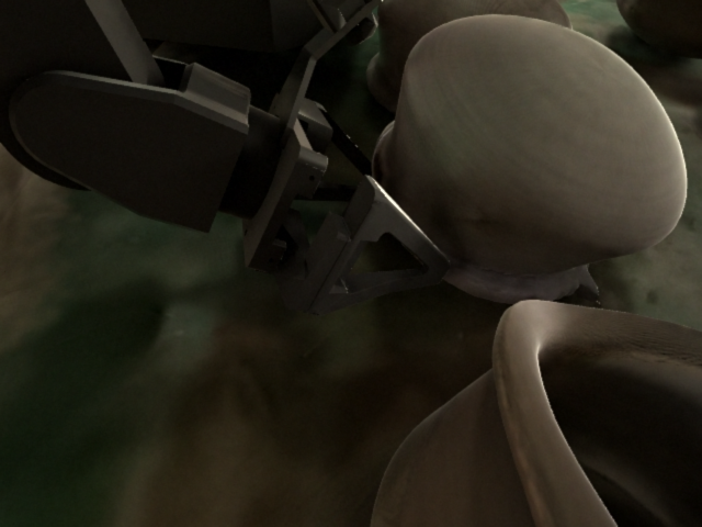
**Question:** distance camera the pot @ (521, 116)
**Answer:** 195 millimetres.

**Question:** the depth at point (272, 184)?
**Answer:** 195 millimetres.

**Question:** Estimate depth: point (444, 116).
**Answer:** 203 millimetres.

**Question:** The pot @ (521, 116) from point (444, 116), distance?
**Answer:** 36 millimetres.

**Question:** how far is it point (58, 359) to point (350, 396)
**Answer:** 163 millimetres.

